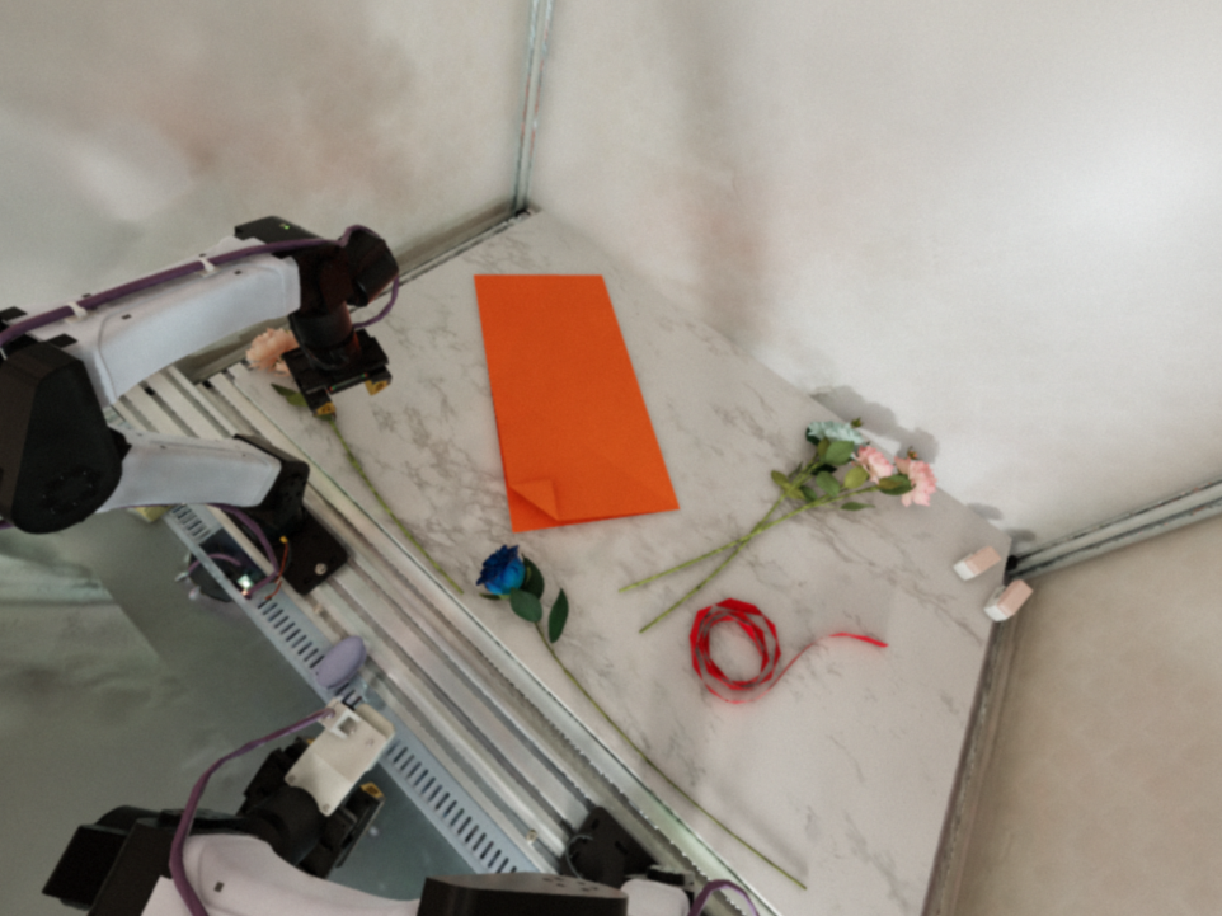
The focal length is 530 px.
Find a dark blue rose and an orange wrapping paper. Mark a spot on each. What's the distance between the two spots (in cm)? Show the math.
Dark blue rose: pixel (529, 577), depth ≈ 65.4 cm
Orange wrapping paper: pixel (600, 447), depth ≈ 84.8 cm
Offset across the image ≈ 17.2 cm
Depth offset = 84.8 - 65.4 = 19.4 cm
Distance = sqrt(offset across the image^2 + depth offset^2) = sqrt(17.2^2 + 19.4^2) = 25.9 cm
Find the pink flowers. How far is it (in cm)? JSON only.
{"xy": [903, 483], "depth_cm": 85.7}
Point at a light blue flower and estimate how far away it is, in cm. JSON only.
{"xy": [839, 447], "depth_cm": 88.5}
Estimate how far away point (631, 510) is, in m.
0.792
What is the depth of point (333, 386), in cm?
61.7
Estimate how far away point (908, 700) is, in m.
0.729
